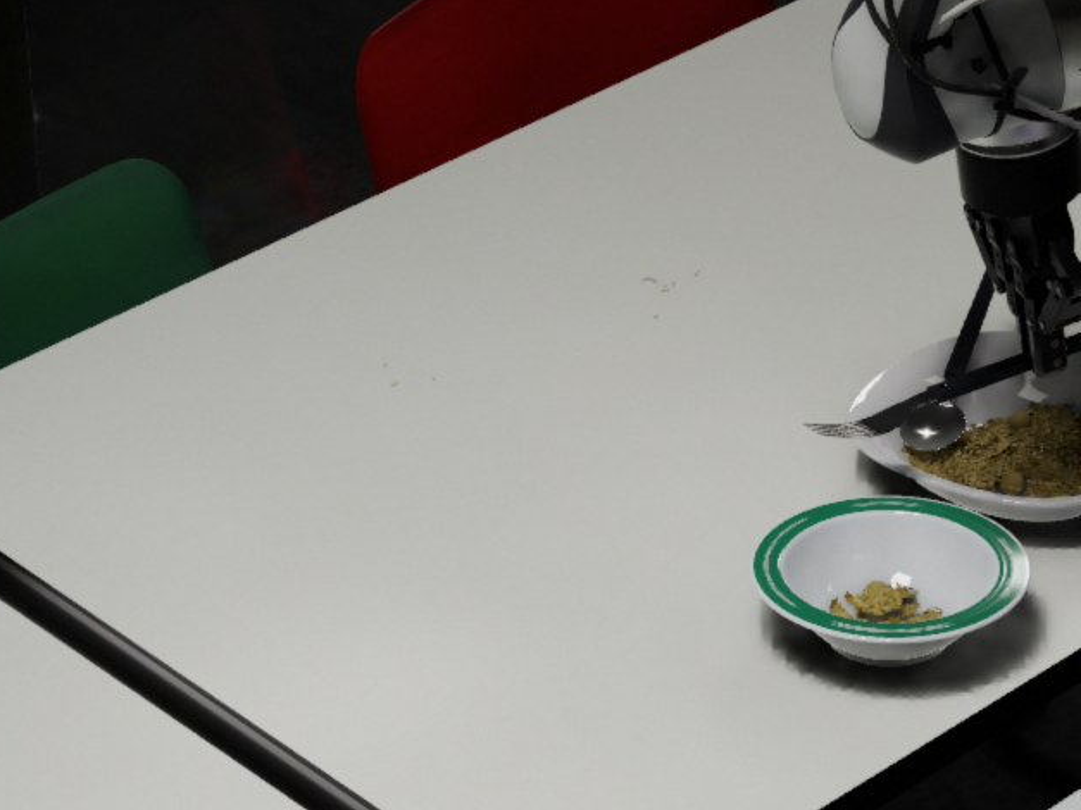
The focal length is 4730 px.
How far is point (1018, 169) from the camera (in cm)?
278.8
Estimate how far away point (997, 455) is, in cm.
298.5
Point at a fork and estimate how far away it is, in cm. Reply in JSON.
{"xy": [985, 373], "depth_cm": 288.9}
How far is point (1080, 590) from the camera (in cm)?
286.7
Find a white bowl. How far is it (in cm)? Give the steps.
Position in the image: (802, 576)
Endpoints: (752, 581), (1028, 581)
Apparent size = 1028 - 752 = 276 px
Actual size ≈ 16.3 cm
Depth = focal length * actual size / apparent size = 4730 * 16.3 / 276 = 279.3 cm
